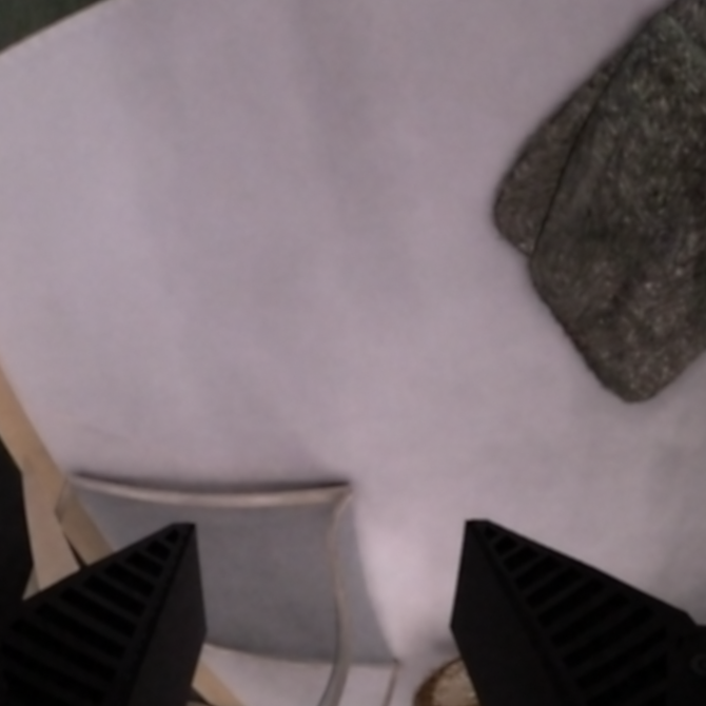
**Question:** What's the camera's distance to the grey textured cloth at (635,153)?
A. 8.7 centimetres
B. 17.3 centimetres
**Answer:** B

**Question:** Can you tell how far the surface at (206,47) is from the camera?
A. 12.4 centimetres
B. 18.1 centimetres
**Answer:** B

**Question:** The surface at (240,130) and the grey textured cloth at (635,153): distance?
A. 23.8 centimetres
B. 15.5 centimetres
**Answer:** B

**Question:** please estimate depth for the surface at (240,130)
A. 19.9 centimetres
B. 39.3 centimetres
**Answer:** A

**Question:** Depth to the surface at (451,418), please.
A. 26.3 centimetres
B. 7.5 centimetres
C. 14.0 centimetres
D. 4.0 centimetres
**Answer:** A

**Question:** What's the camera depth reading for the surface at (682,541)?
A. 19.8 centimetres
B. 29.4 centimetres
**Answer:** B

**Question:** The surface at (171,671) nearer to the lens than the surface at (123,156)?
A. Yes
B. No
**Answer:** A

